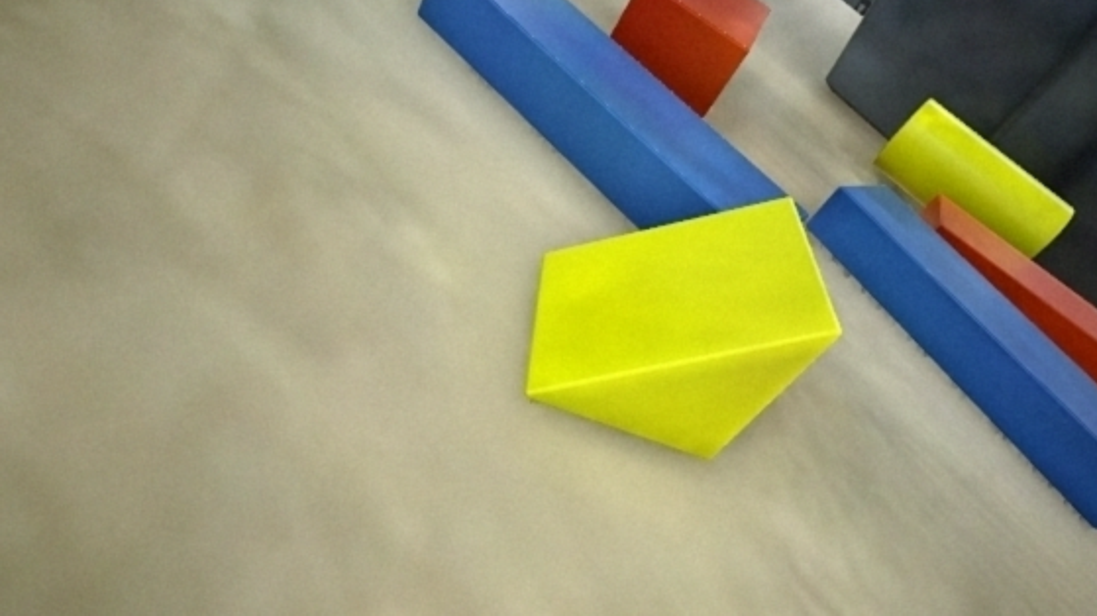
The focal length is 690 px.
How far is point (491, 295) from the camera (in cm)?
10.0
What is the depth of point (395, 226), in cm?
10.0
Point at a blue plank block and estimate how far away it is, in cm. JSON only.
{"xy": [950, 299], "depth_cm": 15.5}
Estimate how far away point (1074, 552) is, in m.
0.13
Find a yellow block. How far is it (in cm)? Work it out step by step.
Position in the image: (693, 352)
Endpoints: (526, 379), (833, 308)
Apparent span = sqrt((833 - 526)^2 + (379 - 308)^2) = 315 px
True span: about 4.0 cm
Distance = focal length * true span / apparent span = 690 * 4.0 / 315 = 8.8 cm
